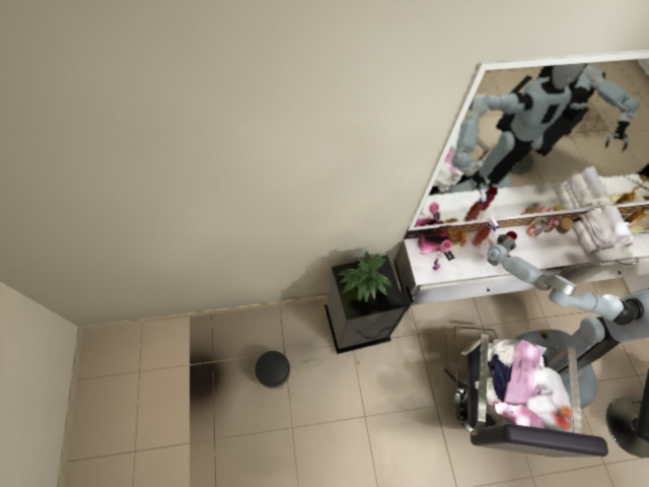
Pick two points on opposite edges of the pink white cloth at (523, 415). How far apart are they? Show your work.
Physical size ≈ 24.9 cm
Edge pixels: (495, 410), (541, 419)
Size in the image = √((541 − 495)² + (419 − 410)²) = 47 px
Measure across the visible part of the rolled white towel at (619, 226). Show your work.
Physical size ≈ 20.9 cm
Edge pixels: (607, 207), (627, 238)
Size in the image = √((627 − 607)² + (238 − 207)²) = 37 px
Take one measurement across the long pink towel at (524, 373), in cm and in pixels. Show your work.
Physical size ≈ 16.4 cm
Edge pixels: (509, 370), (537, 377)
Size in the image = √((537 − 509)² + (377 − 370)²) = 29 px
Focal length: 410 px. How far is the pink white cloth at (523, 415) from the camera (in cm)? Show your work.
Distance from the camera = focal length × physical size / size in the image = 410 × 24.9 / 47 = 217.2 cm
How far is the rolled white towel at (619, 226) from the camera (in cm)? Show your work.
Distance from the camera = focal length × physical size / size in the image = 410 × 20.9 / 37 = 231.6 cm
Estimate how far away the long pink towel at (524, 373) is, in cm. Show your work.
Distance from the camera = focal length × physical size / size in the image = 410 × 16.4 / 29 = 231.9 cm
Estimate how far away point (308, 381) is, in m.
3.003
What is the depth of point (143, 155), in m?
1.580
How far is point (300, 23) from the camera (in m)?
1.196
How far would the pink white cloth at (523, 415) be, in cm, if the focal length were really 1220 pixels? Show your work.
Distance from the camera = focal length × physical size / size in the image = 1220 × 24.9 / 47 = 646.3 cm
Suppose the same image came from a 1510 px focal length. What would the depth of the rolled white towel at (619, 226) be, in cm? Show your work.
Distance from the camera = focal length × physical size / size in the image = 1510 × 20.9 / 37 = 852.9 cm
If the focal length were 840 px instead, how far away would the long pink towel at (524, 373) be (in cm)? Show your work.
Distance from the camera = focal length × physical size / size in the image = 840 × 16.4 / 29 = 475.0 cm
